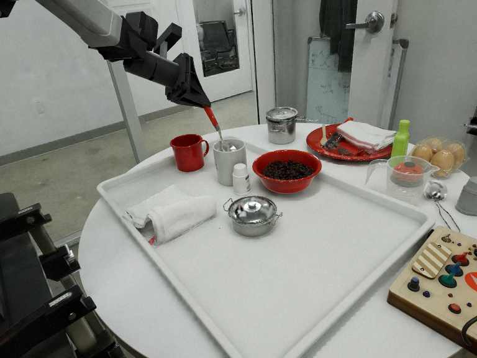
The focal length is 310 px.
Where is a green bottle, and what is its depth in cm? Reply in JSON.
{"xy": [400, 145], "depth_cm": 75.2}
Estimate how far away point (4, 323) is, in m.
0.300
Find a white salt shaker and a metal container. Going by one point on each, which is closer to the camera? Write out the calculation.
White salt shaker: pixel (242, 179), depth ≈ 71.6 cm
Metal container: pixel (286, 130), depth ≈ 94.6 cm
Compare the depths: 71.6 < 94.6
Answer: white salt shaker
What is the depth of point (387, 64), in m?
1.428
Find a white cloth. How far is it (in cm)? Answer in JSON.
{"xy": [166, 212], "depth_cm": 59.3}
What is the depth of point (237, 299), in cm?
48.3
